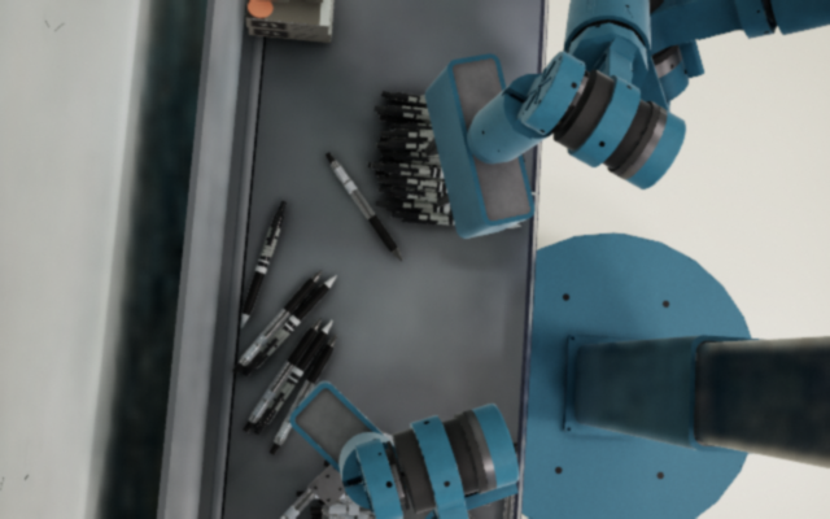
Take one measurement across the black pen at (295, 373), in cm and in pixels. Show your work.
Real size ≈ 14.2 cm
Edges: (255, 434), (331, 320)
Size in the image = sqrt((331 - 255)^2 + (434 - 320)^2) = 137 px
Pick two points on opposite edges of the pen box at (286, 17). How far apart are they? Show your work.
Real size ≈ 8.7 cm
Edges: (246, 17), (330, 17)
Size in the image = 330 - 246 = 84 px
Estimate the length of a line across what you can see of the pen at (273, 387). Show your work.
Real size ≈ 14.1 cm
Edges: (245, 430), (321, 318)
Size in the image = sqrt((321 - 245)^2 + (430 - 318)^2) = 135 px
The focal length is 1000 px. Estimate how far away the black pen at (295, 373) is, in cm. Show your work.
Depth = focal length * real size / size in the image = 1000 * 14.2 / 137 = 103.6 cm
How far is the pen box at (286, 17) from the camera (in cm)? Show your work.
Depth = focal length * real size / size in the image = 1000 * 8.7 / 84 = 103.6 cm
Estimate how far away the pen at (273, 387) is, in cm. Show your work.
Depth = focal length * real size / size in the image = 1000 * 14.1 / 135 = 104.4 cm
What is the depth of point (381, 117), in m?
1.082
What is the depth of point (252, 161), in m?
1.072
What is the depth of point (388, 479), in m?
0.648
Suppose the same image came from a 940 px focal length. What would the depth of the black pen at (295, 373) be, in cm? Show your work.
Depth = focal length * real size / size in the image = 940 * 14.2 / 137 = 97.4 cm
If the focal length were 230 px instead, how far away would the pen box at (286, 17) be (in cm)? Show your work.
Depth = focal length * real size / size in the image = 230 * 8.7 / 84 = 23.8 cm
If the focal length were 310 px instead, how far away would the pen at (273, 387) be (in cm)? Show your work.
Depth = focal length * real size / size in the image = 310 * 14.1 / 135 = 32.4 cm
